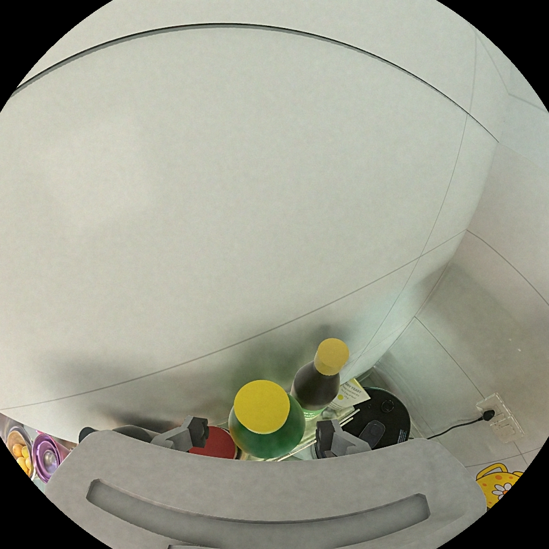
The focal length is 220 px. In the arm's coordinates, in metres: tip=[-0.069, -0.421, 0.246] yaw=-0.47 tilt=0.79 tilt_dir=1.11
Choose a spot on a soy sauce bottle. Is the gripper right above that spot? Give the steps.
Soy sauce bottle: at (315, 397)
Spot straight below the gripper: (269, 440)
Gap right in the image: about 0.052 m
Gap up in the image: about 0.040 m
Image right, in the arm's axes = (cos(yaw), sin(yaw)) = (cos(-0.47), sin(-0.47)) = (0.892, -0.453)
Image up, in the arm's axes = (-sin(yaw), cos(yaw)) = (0.453, 0.892)
Move = gap right * image right + gap up * image up = 0.052 * (0.892, -0.453) + 0.040 * (0.453, 0.892) = (0.065, 0.012) m
New position = tip + move = (-0.069, -0.421) + (0.065, 0.012) = (-0.004, -0.409) m
Distance to move = sqrt(0.065^2 + 0.012^2) = 0.066 m
Lined up (within 0.02 m)? 0.066 >= 0.02, so no
